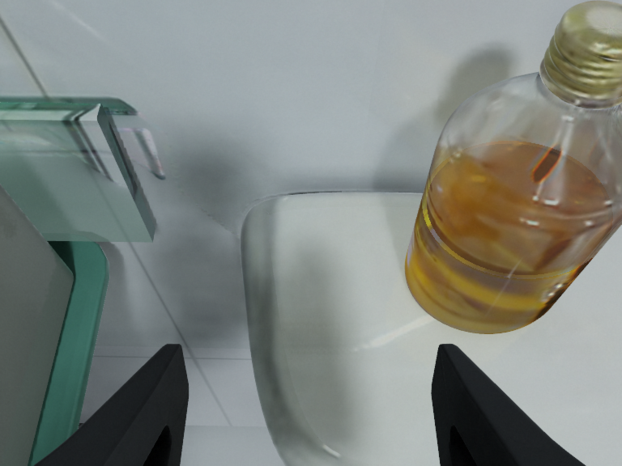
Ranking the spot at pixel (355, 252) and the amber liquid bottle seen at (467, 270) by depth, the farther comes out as the spot at pixel (355, 252).
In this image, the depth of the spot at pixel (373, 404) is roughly 9.9 inches.
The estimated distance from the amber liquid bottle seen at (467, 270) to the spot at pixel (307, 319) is 3.4 inches.
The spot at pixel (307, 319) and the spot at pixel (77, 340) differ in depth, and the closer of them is the spot at pixel (307, 319).
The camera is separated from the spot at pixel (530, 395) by 10.0 inches.
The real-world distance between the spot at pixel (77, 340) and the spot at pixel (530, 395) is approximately 9.9 inches.
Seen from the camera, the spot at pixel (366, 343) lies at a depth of 10.5 inches.
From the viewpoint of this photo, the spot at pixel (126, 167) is 11.7 inches away.
